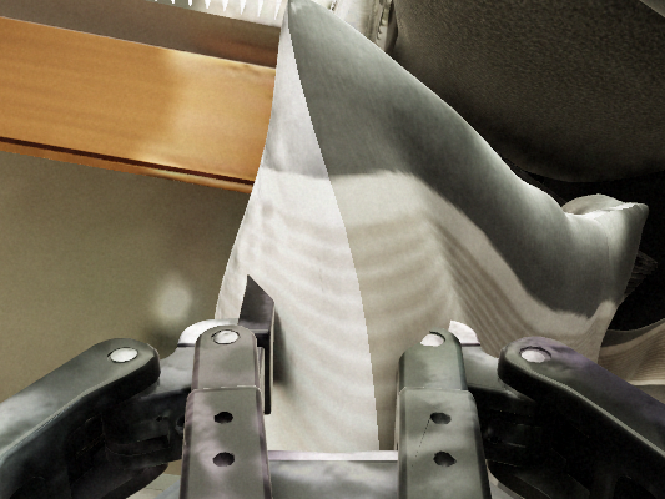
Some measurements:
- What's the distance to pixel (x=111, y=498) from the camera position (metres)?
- 0.120 metres
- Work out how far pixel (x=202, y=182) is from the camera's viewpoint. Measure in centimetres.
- 168.4 centimetres
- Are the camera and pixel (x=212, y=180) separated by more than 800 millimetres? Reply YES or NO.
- YES
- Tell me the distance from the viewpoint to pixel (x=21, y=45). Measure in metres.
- 1.664 metres
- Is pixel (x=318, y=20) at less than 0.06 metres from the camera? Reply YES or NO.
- NO
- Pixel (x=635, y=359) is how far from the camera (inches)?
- 27.0 inches
